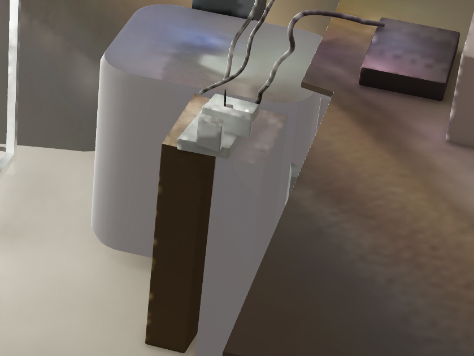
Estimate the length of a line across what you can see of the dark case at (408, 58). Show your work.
Physical size ≈ 15.2 cm
Edge pixels: (367, 50), (452, 67)
Size in the image = sqrt((452 - 367)^2 + (67 - 50)^2) = 87 px
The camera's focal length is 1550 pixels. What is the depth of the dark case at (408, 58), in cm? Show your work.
Distance from the camera = focal length * physical size / size in the image = 1550 * 15.2 / 87 = 270.8 cm
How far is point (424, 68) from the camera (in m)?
2.703
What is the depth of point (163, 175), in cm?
294.5
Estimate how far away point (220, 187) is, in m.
2.930
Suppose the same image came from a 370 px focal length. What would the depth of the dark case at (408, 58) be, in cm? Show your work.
Distance from the camera = focal length * physical size / size in the image = 370 * 15.2 / 87 = 64.6 cm
